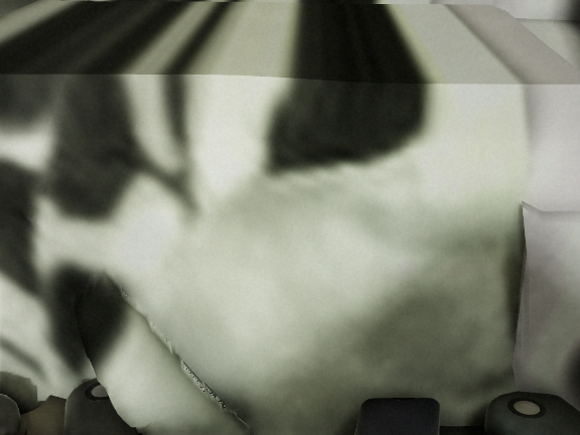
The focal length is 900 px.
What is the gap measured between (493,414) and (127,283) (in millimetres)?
61

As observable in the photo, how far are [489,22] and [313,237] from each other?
0.074 meters

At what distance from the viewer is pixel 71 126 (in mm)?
137

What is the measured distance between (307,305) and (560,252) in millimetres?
39

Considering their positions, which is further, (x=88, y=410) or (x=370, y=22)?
(x=370, y=22)

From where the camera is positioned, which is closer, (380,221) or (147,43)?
(380,221)

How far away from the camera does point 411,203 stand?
0.440ft

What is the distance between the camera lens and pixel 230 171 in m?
0.139

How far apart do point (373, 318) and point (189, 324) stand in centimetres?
2.9

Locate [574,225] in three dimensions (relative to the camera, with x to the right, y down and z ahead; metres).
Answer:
(0.042, 0.001, 0.132)

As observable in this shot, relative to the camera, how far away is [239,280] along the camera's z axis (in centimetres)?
14.1

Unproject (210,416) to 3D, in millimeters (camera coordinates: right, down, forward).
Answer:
(-12, 30, 136)

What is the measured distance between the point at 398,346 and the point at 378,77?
0.137 ft

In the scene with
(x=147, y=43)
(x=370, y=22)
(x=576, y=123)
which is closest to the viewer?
(x=576, y=123)

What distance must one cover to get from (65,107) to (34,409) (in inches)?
2.09

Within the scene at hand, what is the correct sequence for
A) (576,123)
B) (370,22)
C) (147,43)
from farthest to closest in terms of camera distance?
(370,22), (147,43), (576,123)

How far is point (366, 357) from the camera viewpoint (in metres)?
0.140

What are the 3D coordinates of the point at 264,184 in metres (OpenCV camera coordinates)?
(-0.004, -0.005, 0.139)

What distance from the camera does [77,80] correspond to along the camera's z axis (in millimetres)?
136

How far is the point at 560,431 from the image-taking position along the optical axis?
5.19 inches

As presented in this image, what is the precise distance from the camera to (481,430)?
0.142m

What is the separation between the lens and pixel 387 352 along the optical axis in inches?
5.49
